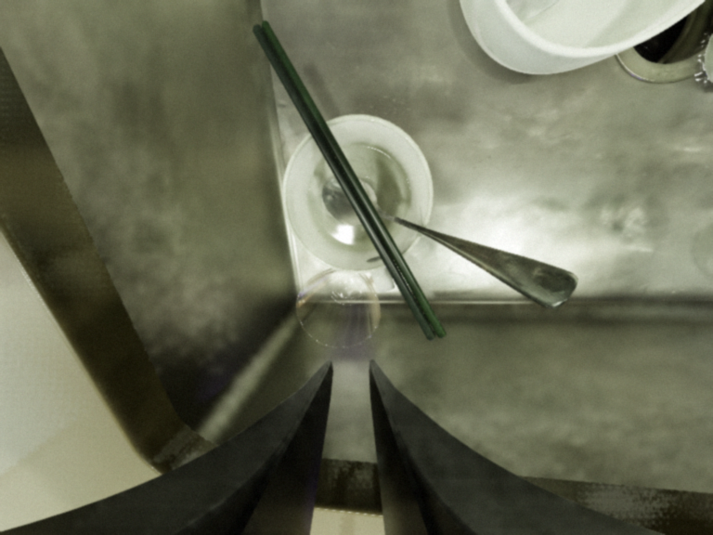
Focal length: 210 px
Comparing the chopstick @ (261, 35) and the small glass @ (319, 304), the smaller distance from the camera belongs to the chopstick.
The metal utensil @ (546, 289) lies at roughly 0.108 meters from the camera.
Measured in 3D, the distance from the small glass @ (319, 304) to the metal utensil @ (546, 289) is 0.183 meters.
